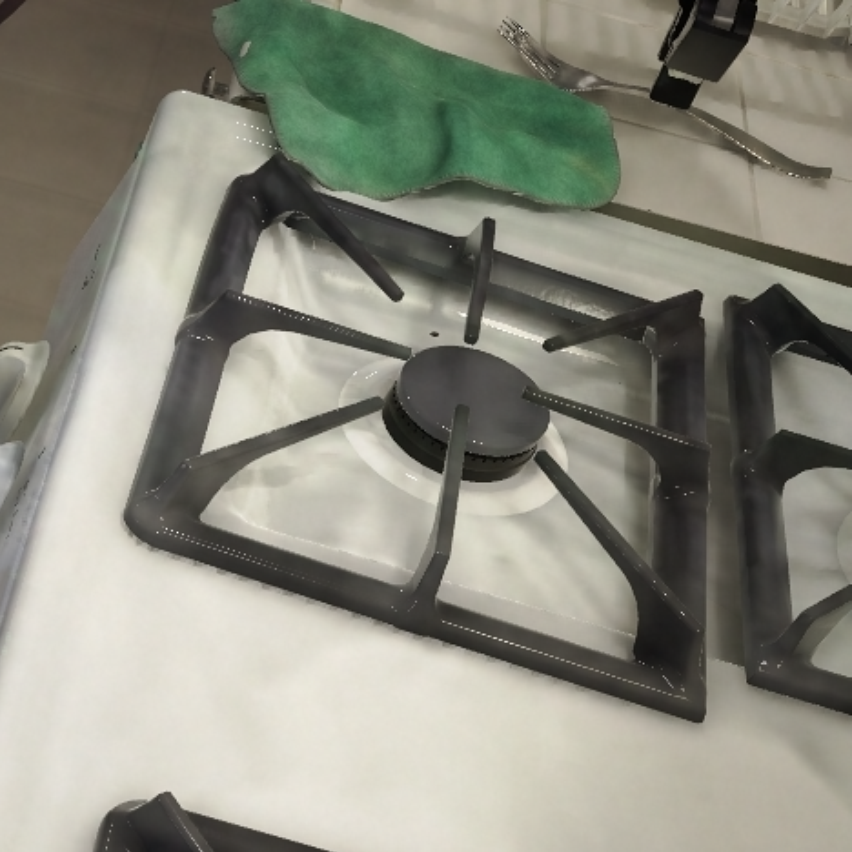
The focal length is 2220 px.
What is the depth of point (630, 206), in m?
1.09
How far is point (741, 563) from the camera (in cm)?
90.8
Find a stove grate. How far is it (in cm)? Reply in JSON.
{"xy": [761, 494], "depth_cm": 93.8}
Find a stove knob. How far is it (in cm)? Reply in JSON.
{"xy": [10, 394], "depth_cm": 97.8}
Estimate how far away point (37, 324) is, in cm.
241.5
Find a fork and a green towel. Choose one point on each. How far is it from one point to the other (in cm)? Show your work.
Fork: at (550, 73), depth: about 116.2 cm
Green towel: at (406, 90), depth: about 108.6 cm
Gap in the image plane: about 8.6 cm
Depth gap = 116.2 - 108.6 = 7.6 cm
Total distance = sqrt(gap in the image plane^2 + depth gap^2) = sqrt(8.6^2 + 7.6^2) = 11.5 cm
